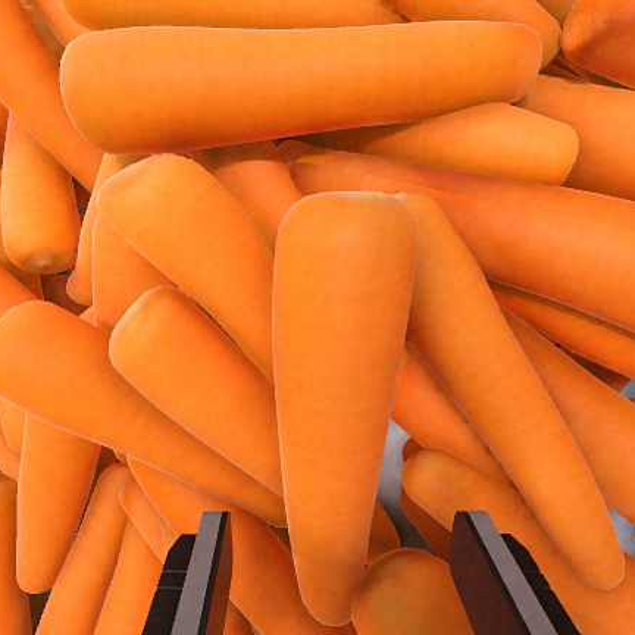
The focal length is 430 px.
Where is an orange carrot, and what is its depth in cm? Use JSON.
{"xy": [569, 238], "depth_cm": 14.5}
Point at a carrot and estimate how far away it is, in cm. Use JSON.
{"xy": [434, 69], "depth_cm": 15.2}
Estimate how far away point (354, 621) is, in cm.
17.9
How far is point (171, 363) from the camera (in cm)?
16.1
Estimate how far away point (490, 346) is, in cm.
15.6
